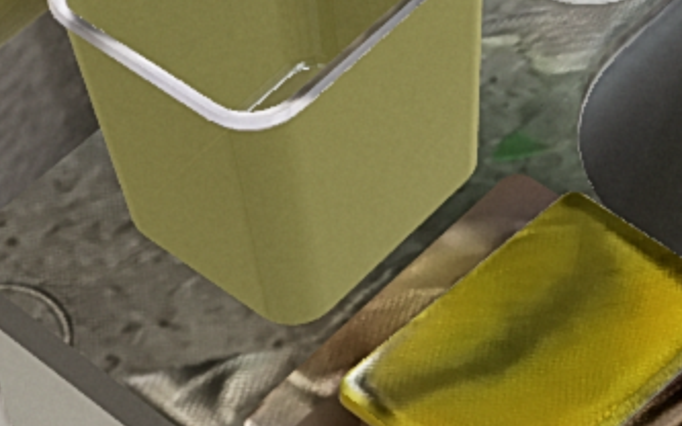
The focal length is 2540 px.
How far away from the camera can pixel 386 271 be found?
2.938ft

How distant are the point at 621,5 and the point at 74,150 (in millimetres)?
214

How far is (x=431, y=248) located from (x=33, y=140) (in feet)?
0.508

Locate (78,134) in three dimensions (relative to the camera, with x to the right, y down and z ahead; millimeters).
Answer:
(-97, -29, 940)

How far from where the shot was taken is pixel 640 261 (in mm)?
837

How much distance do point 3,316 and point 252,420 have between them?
0.423 ft

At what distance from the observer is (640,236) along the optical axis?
845mm

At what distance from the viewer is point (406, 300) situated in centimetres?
86.1

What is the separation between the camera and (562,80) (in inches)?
37.18

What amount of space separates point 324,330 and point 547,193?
9.1cm

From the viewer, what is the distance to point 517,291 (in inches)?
32.57

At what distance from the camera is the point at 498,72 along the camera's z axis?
950mm

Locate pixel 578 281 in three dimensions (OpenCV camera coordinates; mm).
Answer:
(78, 22, 831)

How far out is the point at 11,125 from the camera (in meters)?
0.906
